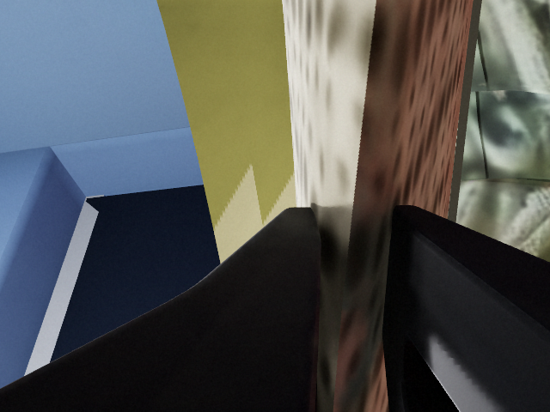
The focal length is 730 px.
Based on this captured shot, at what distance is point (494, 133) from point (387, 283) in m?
0.906

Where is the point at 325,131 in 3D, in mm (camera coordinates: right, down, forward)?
(4, -6, 61)

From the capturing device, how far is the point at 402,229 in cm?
6.4

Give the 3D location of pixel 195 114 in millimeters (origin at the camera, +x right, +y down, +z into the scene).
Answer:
(-19, -21, 170)

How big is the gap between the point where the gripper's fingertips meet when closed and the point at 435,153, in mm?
30

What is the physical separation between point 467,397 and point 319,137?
2.8 centimetres

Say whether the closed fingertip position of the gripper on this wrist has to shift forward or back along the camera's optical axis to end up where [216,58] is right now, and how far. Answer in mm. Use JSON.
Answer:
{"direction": "forward", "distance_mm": 96}

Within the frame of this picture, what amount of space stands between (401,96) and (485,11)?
0.767 m

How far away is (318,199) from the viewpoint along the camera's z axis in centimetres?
6.5

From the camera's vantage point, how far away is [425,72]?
7.6cm

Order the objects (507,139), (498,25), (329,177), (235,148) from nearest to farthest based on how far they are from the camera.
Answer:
(329,177) < (235,148) < (498,25) < (507,139)

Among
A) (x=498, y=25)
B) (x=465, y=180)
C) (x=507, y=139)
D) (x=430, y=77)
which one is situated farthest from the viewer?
(x=465, y=180)

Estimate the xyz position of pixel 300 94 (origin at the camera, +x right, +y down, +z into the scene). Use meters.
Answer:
(0.003, -0.012, 0.079)

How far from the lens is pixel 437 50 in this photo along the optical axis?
0.272 ft

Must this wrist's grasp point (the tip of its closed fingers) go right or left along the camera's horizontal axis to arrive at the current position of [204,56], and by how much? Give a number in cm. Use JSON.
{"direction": "left", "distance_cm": 2.4}

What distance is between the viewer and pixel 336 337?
0.062 metres

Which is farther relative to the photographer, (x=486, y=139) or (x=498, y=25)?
(x=486, y=139)

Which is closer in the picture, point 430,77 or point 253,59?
point 430,77

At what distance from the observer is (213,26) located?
0.567 feet

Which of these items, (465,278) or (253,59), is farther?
(253,59)

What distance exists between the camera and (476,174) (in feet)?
3.223

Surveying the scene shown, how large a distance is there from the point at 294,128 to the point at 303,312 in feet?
0.191

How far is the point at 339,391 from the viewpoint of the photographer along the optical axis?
0.065 meters

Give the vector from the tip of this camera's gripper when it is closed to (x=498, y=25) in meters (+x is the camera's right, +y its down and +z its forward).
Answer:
(0.232, -0.200, 0.699)

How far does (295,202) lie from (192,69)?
4.1cm

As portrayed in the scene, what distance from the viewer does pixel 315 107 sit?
0.066 meters
